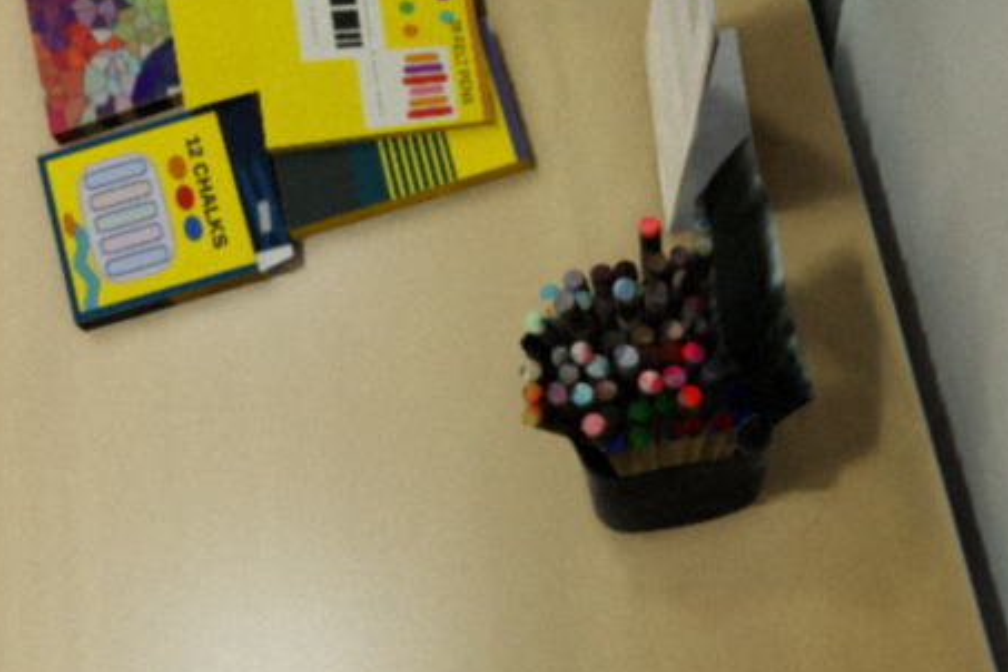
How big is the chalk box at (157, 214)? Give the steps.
Real span ~ 16.7 cm
Endpoints: (55, 244), (273, 181)
Span in the image = sqrt((273 - 55)**2 + (244 - 181)**2) = 227 px
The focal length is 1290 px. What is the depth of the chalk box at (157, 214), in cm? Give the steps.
Distance from the camera = focal length * real span / span in the image = 1290 * 16.7 / 227 = 94.9 cm
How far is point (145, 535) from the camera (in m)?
0.911
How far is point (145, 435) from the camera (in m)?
0.939
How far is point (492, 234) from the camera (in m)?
1.009
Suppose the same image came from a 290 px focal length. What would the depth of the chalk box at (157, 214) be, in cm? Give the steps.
Distance from the camera = focal length * real span / span in the image = 290 * 16.7 / 227 = 21.3 cm
